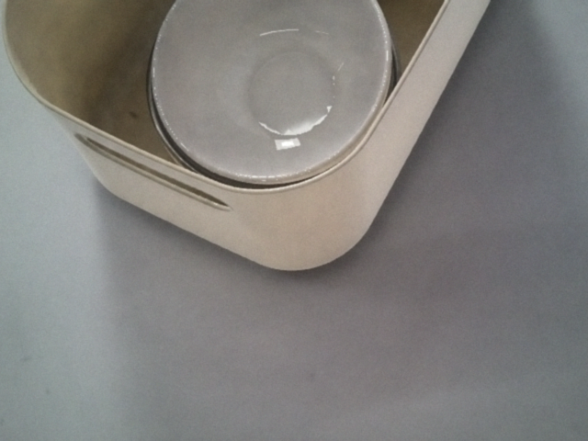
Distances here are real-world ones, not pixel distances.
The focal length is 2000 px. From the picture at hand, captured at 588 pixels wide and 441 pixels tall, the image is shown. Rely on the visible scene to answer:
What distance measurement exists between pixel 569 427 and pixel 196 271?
0.196 metres

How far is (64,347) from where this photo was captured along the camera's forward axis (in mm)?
974

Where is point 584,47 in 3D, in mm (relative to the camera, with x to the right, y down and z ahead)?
(146, -87, 1002)

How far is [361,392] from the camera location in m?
0.953

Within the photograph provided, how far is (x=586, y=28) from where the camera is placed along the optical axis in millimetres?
1005

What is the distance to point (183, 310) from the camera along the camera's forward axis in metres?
0.975

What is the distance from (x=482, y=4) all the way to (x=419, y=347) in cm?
17.2

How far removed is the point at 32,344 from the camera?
0.977 m

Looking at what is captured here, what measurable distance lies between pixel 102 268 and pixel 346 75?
0.503ft

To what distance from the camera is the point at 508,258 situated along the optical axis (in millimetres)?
969

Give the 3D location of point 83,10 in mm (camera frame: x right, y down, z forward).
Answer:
(-100, -99, 950)

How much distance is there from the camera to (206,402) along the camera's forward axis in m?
0.959

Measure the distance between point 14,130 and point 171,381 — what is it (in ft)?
0.514

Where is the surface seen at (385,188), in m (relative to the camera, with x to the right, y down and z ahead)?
(0.044, -0.015, 0.959)

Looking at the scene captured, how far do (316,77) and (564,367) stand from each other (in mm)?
183

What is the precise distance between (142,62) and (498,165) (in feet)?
0.616

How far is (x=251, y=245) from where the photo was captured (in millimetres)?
936

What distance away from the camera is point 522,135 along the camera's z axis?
3.246ft
